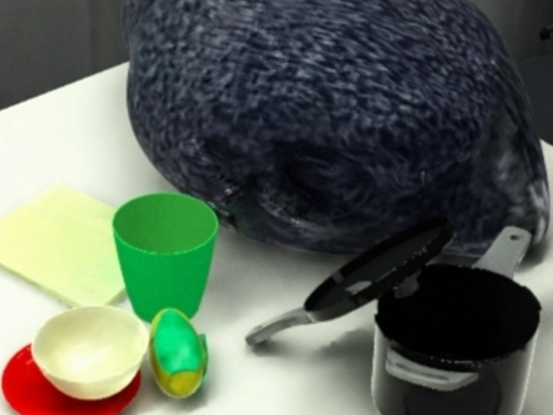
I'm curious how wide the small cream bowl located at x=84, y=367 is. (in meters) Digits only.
0.080
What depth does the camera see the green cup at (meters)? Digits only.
1.082
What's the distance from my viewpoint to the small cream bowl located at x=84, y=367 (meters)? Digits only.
1.080
